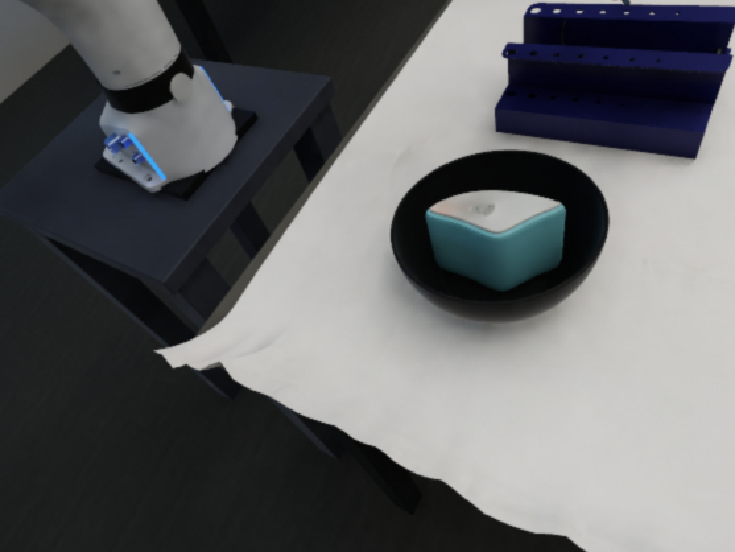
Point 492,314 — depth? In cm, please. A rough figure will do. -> 39cm
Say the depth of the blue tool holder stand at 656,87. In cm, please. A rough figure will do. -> 50cm
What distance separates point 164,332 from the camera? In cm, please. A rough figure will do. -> 114cm
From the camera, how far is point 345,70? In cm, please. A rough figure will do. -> 221cm
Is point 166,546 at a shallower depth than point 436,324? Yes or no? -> no
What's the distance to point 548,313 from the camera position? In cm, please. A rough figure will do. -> 44cm
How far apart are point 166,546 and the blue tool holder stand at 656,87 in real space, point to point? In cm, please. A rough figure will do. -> 134cm
